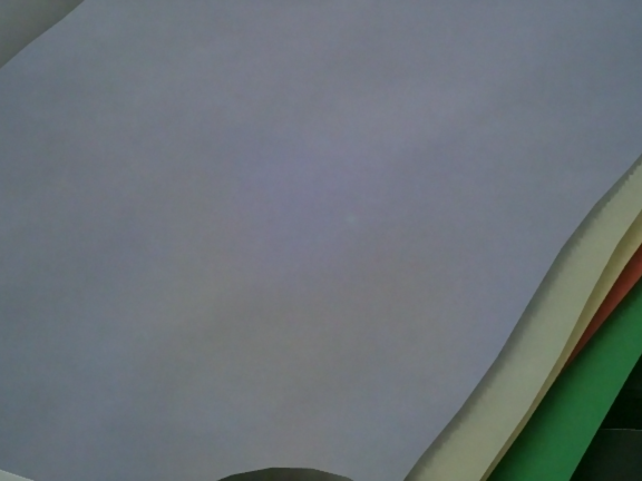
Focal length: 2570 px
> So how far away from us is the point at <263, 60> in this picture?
23.6 inches
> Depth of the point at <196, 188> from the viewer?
22.0 inches
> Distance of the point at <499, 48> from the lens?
21.9 inches
